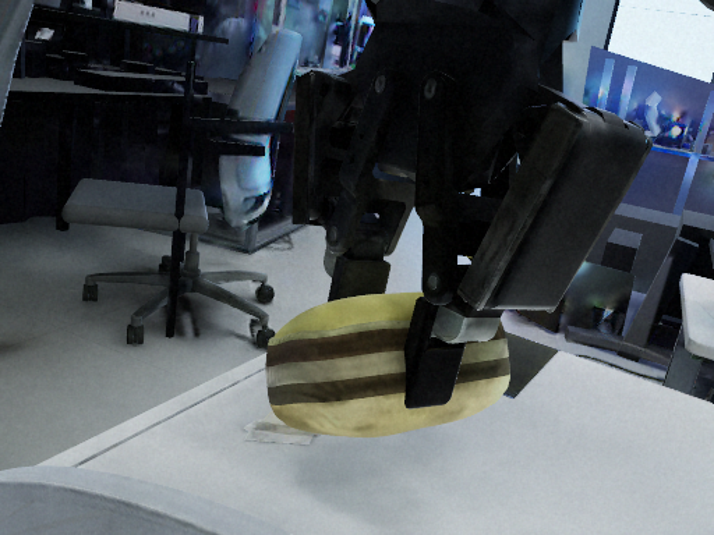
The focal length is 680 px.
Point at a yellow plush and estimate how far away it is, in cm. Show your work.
Position in the image: (313, 379)
Opposite edges: (379, 294), (394, 434)
Apparent size = √((394 - 379)² + (434 - 294)²) = 141 px
True size ≈ 4.6 cm
Depth = focal length · true size / apparent size = 680 · 4.6 / 141 = 22.2 cm
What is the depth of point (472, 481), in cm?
27.0
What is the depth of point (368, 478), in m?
0.260
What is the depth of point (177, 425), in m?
0.273
